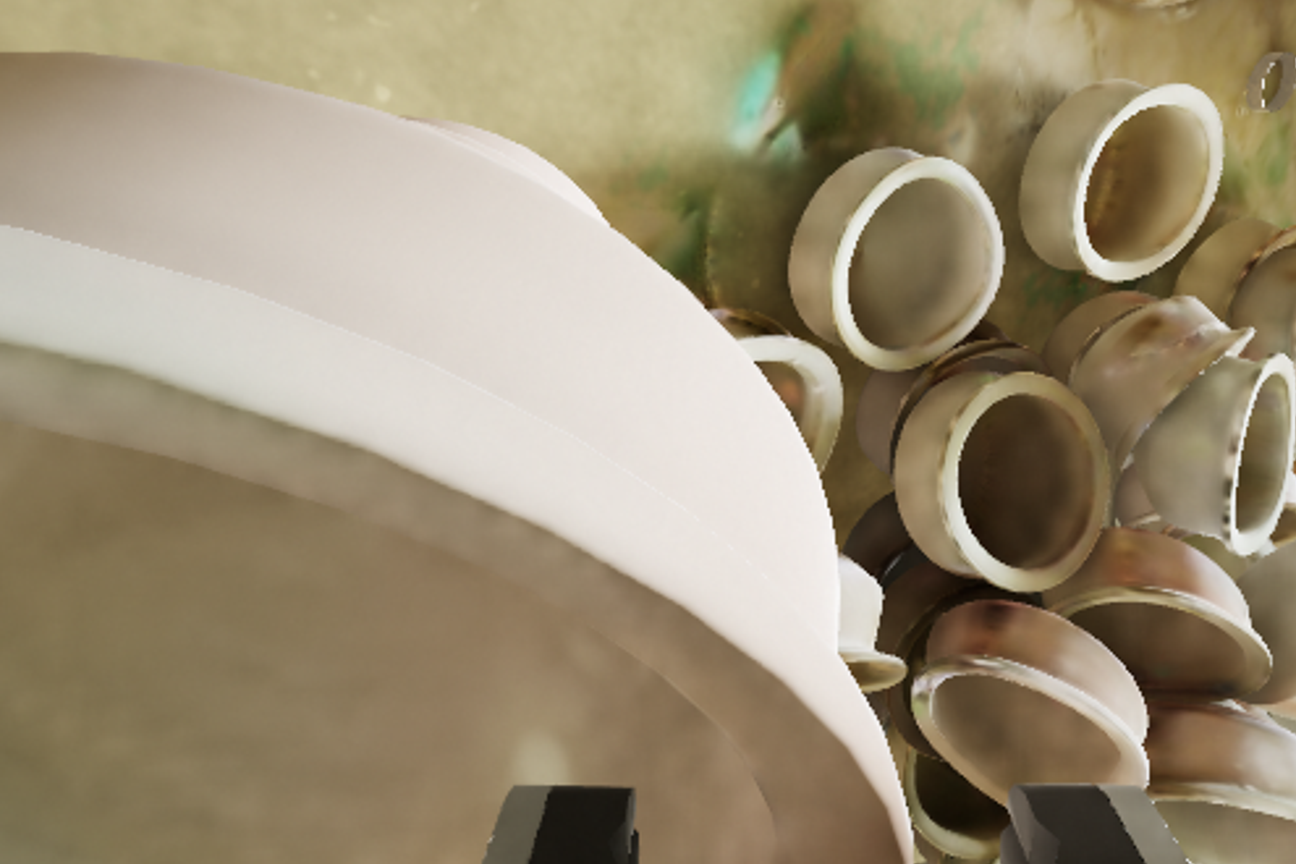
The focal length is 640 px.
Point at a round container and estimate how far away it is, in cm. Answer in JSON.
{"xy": [886, 302], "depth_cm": 44.9}
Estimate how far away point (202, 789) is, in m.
0.128
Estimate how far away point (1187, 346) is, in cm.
41.1
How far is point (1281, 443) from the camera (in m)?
0.456
